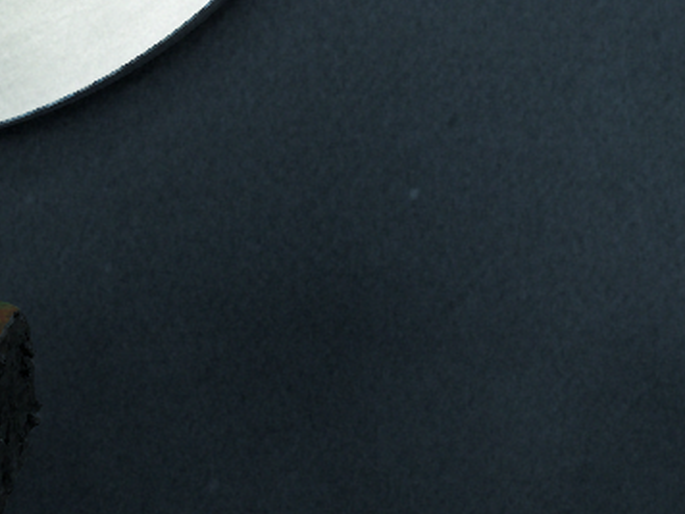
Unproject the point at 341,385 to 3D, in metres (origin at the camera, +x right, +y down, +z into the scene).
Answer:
(0.000, 0.016, 0.147)

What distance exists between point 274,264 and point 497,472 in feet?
0.12

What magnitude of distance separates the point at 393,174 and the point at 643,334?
0.118 ft

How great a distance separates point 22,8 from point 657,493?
95mm

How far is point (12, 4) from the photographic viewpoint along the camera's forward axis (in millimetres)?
133

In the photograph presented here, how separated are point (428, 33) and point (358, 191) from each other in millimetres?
21

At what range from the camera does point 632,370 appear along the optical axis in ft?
0.48

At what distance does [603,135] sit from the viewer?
142 millimetres

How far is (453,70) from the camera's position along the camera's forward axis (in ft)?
0.46

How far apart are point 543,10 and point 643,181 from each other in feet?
0.08

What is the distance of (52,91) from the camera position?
134 millimetres

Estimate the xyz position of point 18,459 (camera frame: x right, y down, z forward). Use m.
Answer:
(-0.026, 0.016, 0.096)

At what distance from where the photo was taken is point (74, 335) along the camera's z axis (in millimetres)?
146

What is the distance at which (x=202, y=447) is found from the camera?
0.485 feet

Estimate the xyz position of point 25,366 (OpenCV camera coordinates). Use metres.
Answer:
(-0.025, 0.009, 0.095)

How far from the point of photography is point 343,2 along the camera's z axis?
0.461 feet

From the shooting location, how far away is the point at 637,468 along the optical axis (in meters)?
0.15
